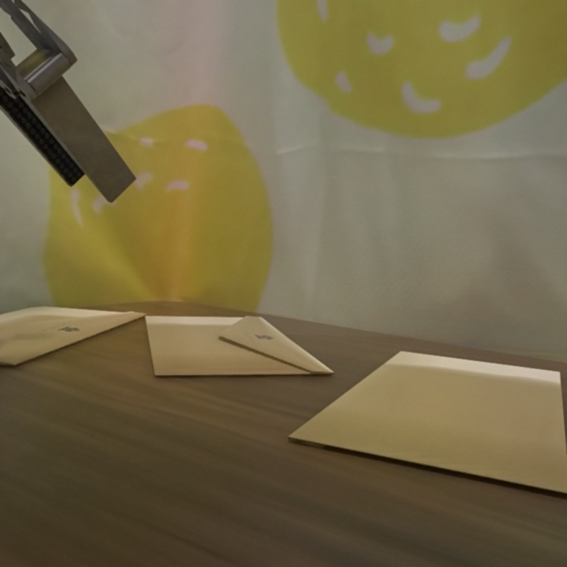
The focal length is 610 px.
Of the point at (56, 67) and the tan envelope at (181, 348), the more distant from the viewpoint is the tan envelope at (181, 348).
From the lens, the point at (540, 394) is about 34.5 cm away.
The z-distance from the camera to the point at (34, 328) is 45.1 cm.
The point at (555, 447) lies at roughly 25.8 cm from the camera.
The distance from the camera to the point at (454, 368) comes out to 39.9 cm.
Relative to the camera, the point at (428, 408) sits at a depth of 30.6 cm.
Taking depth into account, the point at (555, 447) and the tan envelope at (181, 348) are 24.6 cm apart.
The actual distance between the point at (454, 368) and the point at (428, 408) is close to 10.2 cm.
